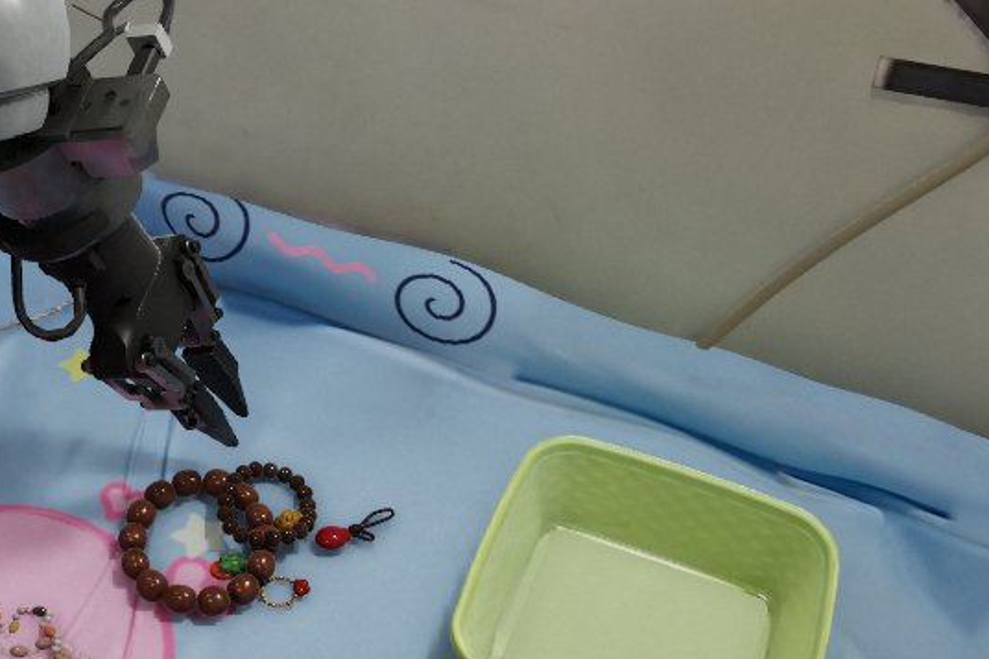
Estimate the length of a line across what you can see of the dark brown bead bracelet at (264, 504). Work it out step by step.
Physical span: about 5.8 cm
Edge pixels: (217, 504), (315, 504)
Span in the image = 315 - 217 = 98 px
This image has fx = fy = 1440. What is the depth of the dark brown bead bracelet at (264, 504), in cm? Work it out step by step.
Distance from the camera = focal length * physical span / span in the image = 1440 * 5.8 / 98 = 85.2 cm
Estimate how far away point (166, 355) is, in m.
0.742
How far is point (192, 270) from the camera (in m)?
0.766
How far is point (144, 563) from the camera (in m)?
0.802
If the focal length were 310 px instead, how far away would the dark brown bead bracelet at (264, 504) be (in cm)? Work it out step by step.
Distance from the camera = focal length * physical span / span in the image = 310 * 5.8 / 98 = 18.3 cm
